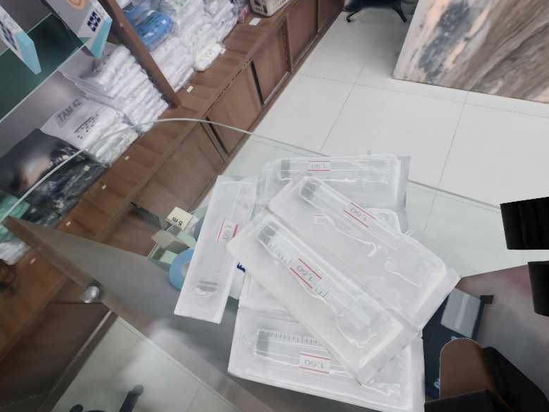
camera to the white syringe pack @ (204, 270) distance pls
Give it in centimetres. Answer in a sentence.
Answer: The white syringe pack @ (204, 270) sits 17.2 cm from the camera.
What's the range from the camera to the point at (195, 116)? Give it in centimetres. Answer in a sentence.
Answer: The photo places the point at (195, 116) at a depth of 107.2 cm.
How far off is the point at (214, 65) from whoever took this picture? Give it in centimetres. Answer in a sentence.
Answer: Looking through the camera, the point at (214, 65) is about 121.9 cm away.
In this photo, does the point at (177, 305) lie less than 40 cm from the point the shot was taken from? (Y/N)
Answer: Y.
